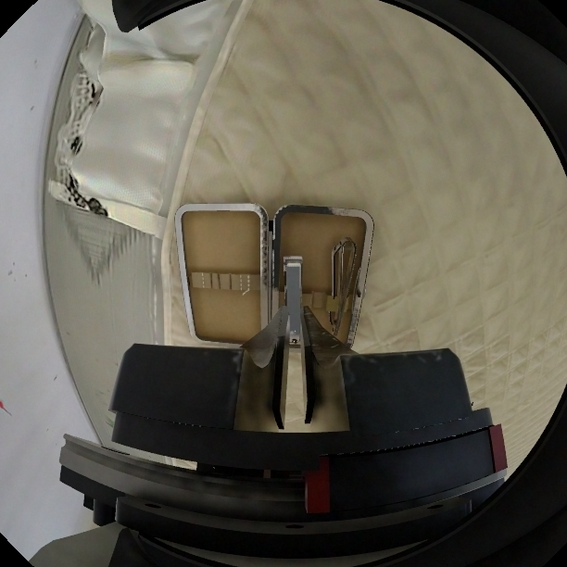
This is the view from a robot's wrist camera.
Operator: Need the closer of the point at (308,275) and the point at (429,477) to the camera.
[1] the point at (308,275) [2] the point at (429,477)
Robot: [2] the point at (429,477)
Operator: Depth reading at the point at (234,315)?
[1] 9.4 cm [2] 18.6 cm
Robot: [2] 18.6 cm
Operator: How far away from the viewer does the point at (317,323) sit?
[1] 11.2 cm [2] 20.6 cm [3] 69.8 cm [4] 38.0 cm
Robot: [1] 11.2 cm
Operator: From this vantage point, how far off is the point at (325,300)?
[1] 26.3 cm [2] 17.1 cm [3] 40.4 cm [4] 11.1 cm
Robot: [2] 17.1 cm
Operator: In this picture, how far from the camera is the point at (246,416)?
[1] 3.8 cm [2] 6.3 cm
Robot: [1] 3.8 cm
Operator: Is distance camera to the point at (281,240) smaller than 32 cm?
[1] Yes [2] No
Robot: [1] Yes
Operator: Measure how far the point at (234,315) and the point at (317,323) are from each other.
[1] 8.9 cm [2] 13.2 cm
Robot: [1] 8.9 cm
